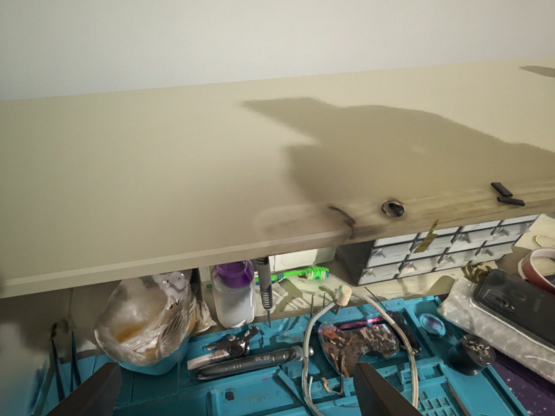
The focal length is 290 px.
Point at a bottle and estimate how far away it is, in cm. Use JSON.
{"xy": [237, 316], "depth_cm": 29.7}
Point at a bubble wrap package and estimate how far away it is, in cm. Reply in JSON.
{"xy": [548, 367], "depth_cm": 26.9}
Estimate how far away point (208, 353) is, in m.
0.299
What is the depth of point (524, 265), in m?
0.369
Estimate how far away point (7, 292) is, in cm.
14.4
